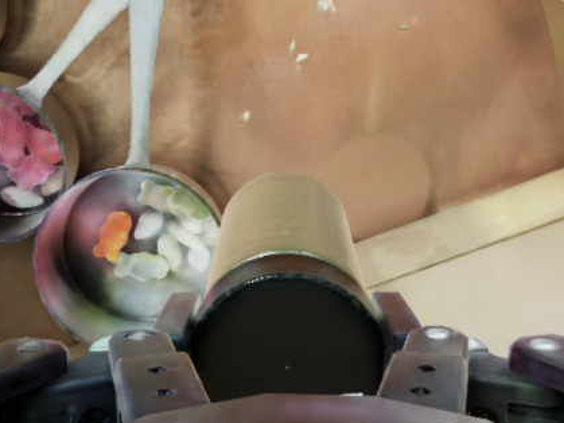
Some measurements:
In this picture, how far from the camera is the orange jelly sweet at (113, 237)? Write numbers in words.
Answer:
thirty-three centimetres
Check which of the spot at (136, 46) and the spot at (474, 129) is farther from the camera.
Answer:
the spot at (474, 129)
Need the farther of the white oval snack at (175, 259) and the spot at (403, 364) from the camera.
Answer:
the white oval snack at (175, 259)
